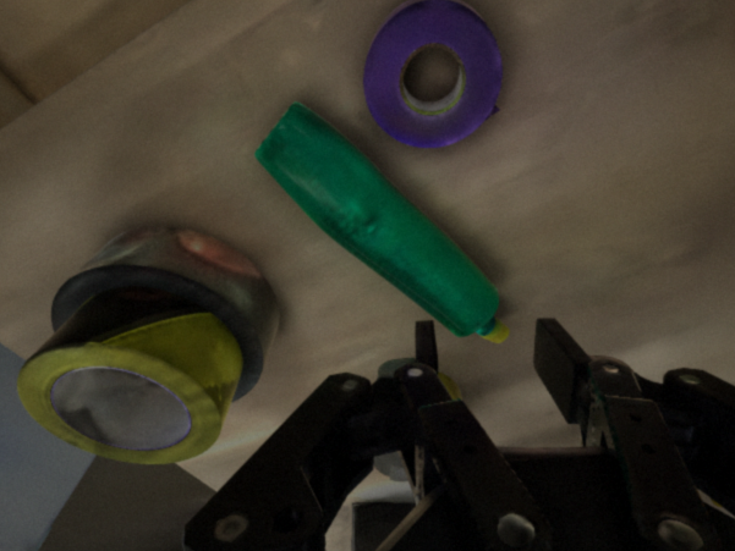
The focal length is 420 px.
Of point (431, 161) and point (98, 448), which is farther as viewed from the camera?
point (98, 448)

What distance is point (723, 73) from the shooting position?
0.219 metres

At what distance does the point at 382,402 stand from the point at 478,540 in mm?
55

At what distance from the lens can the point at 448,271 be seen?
0.273m

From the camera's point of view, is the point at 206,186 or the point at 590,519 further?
the point at 206,186

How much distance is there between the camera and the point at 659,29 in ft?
0.688

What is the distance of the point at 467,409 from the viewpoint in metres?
0.094

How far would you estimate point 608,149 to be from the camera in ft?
0.815

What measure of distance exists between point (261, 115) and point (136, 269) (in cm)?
11.9

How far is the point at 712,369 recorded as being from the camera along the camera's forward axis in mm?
355

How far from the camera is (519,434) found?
425 millimetres

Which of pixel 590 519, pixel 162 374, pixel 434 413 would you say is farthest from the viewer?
pixel 162 374

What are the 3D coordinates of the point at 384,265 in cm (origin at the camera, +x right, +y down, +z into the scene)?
(1.2, -0.6, 27.1)

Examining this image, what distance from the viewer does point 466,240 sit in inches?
11.54

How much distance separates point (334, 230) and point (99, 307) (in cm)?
14.2

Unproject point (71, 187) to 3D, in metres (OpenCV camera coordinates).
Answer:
(-0.191, -0.057, 0.289)

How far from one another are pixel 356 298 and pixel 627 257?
202 millimetres
